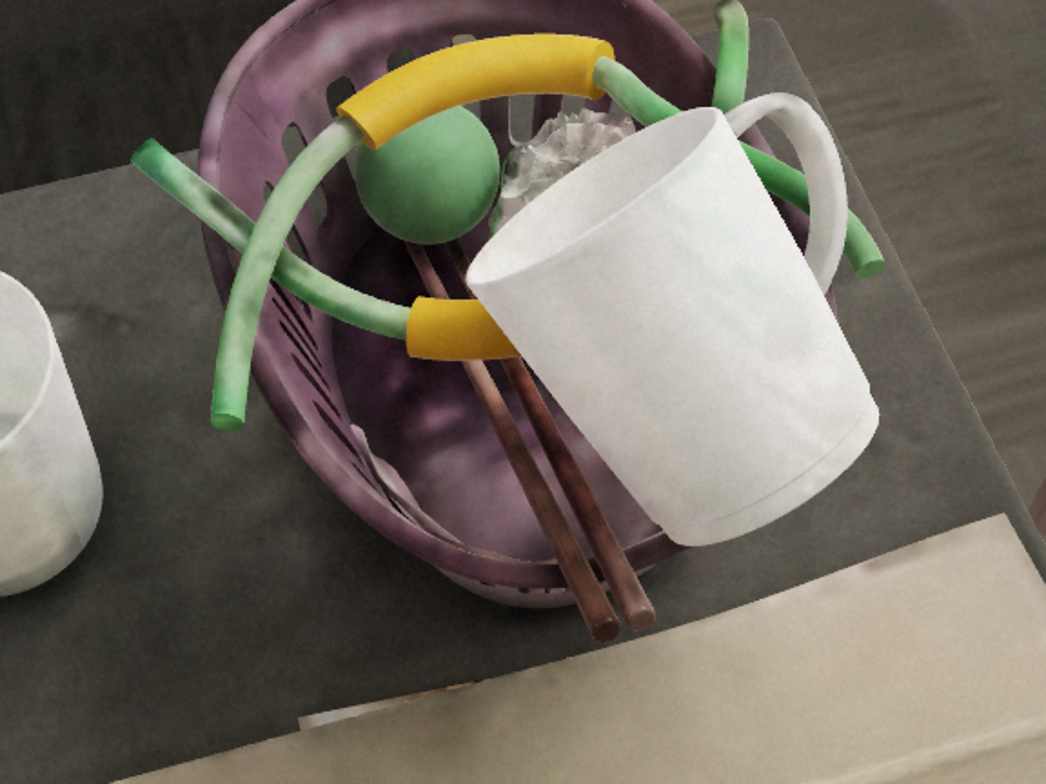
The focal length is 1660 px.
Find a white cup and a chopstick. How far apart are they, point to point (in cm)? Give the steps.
White cup: pixel (725, 387), depth: about 37.6 cm
Chopstick: pixel (605, 630), depth: about 38.9 cm
Offset in the image plane: about 6.3 cm
Depth offset = 38.9 - 37.6 = 1.3 cm
Straight-line distance = sqrt(offset in the image plane^2 + depth offset^2) = sqrt(6.3^2 + 1.3^2) = 6.4 cm
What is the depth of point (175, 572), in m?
0.515
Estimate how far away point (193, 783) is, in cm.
47.9
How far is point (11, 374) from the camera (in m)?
0.520
